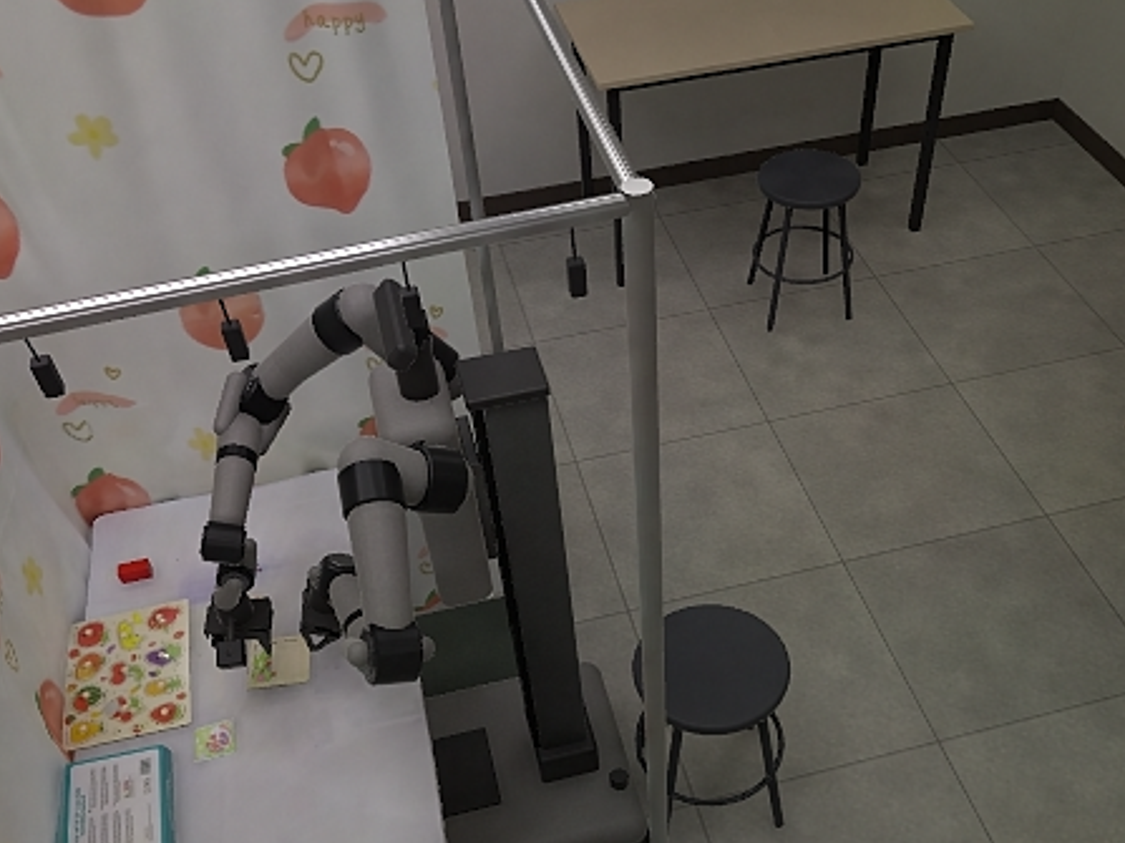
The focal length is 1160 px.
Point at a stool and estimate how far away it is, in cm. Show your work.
Position in the image: (733, 673)
Endpoints: (727, 607), (727, 805)
Size in the image = 805 - 607 = 198 px
True size ≈ 41.9 cm
Depth = focal length × true size / size in the image = 1160 × 41.9 / 198 = 245.5 cm
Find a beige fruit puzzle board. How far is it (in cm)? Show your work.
Position in the image: (184, 665)
Endpoints: (65, 689), (191, 661)
Size in the image = √((191 - 65)² + (689 - 661)²) = 129 px
True size ≈ 21.3 cm
Depth = focal length × true size / size in the image = 1160 × 21.3 / 129 = 191.5 cm
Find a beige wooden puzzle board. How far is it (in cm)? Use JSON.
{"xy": [295, 658], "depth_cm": 203.0}
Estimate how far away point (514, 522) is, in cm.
191.5
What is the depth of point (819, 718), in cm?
279.5
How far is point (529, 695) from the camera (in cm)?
228.7
